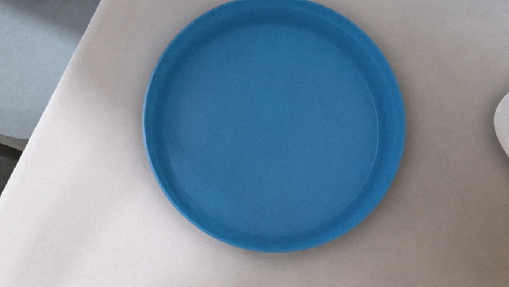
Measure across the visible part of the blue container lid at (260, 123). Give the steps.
Real span ≈ 13.5 cm
Edges: (141, 123), (405, 123)
Apparent span = 405 - 141 = 264 px
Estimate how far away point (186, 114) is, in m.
0.167
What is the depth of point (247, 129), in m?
0.167
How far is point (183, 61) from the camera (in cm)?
17.1
